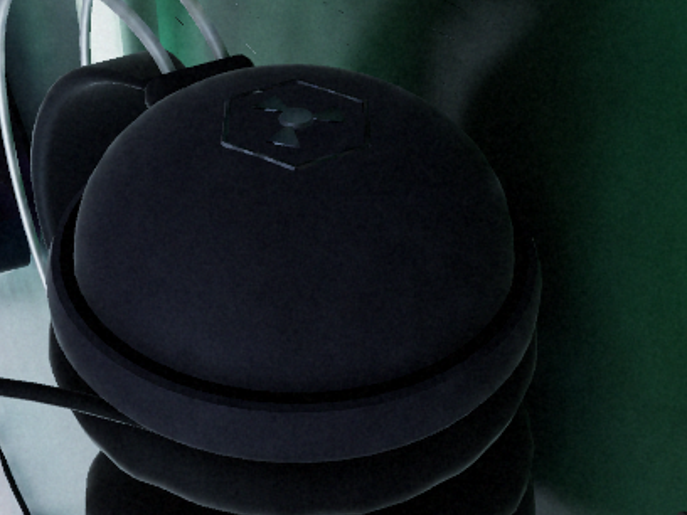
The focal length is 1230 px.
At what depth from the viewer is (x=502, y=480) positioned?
255 millimetres

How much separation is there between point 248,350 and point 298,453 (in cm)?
2.1

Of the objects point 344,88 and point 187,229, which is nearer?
point 187,229

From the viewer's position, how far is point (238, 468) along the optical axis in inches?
8.83

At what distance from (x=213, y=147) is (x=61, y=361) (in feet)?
0.182

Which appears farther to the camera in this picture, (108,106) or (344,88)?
(108,106)

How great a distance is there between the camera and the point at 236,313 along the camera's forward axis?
0.214 m

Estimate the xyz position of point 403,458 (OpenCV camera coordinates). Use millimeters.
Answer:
(11, 38, 228)

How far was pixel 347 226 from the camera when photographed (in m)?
0.217

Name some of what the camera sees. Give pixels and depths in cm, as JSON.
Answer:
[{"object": "dark headset", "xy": [266, 456], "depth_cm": 22.0}]

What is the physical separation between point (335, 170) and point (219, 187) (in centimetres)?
2.1

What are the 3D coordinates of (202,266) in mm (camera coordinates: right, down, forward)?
(-25, 2, 216)

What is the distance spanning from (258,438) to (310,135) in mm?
58

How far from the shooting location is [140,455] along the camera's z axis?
0.230m

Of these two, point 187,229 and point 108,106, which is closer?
point 187,229

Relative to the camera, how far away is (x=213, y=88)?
248 mm

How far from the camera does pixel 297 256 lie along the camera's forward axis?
214 mm

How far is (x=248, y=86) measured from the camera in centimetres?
24.7
